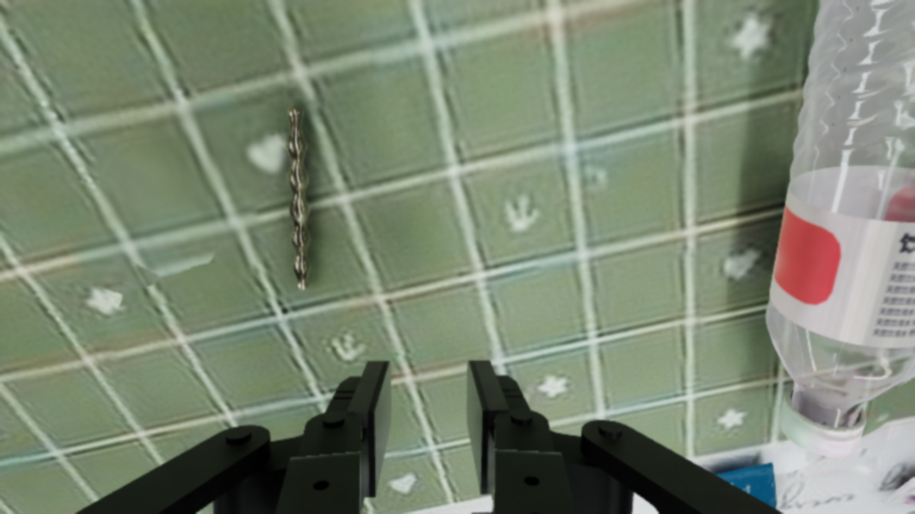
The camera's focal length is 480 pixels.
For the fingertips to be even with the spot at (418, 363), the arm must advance nine centimetres.
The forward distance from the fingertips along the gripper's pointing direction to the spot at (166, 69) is five centimetres.
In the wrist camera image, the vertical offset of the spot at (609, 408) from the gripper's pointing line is six centimetres down.
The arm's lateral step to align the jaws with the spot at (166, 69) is nine centimetres left.
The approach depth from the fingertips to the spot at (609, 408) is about ten centimetres.
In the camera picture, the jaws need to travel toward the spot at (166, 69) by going up.
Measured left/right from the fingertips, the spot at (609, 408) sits ten centimetres right.
